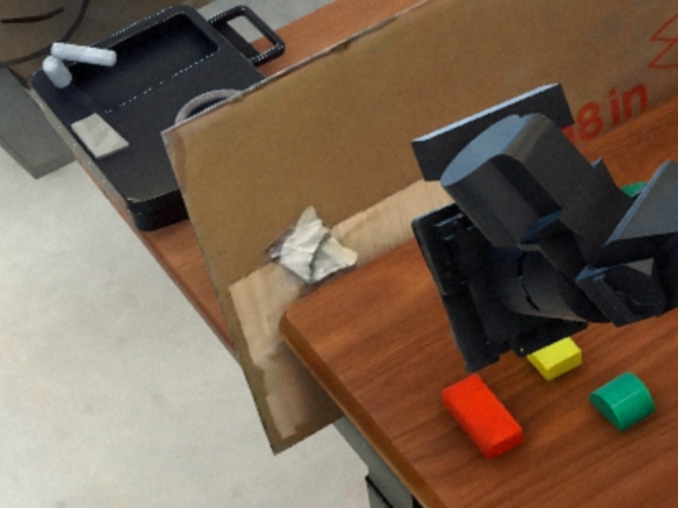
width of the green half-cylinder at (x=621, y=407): 0.03m
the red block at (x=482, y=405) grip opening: 0.03m
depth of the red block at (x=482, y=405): 1.33m
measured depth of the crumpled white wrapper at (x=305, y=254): 1.44m
